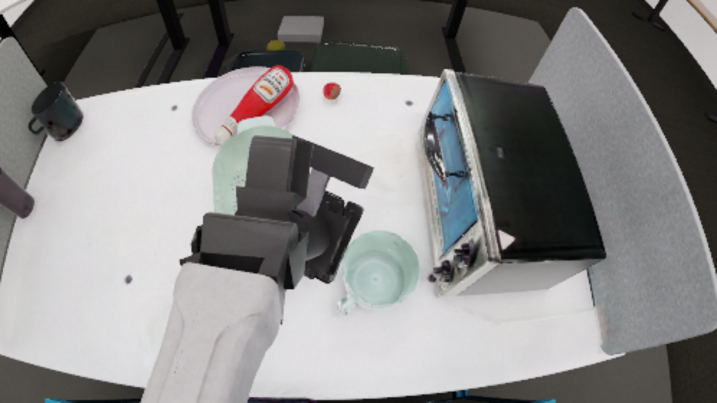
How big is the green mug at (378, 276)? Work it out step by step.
True size ~ 13.3 cm
Endpoints: (378, 230), (378, 309)
Size in pixels = 309 - 230 = 79 px
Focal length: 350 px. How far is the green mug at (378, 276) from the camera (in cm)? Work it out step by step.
Depth = focal length * true size / size in pixels = 350 * 13.3 / 79 = 58.9 cm
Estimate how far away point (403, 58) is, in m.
1.50
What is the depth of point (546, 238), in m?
0.46
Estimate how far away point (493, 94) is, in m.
0.57
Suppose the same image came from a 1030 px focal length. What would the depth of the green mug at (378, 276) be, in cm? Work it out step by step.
Depth = focal length * true size / size in pixels = 1030 * 13.3 / 79 = 173.4 cm
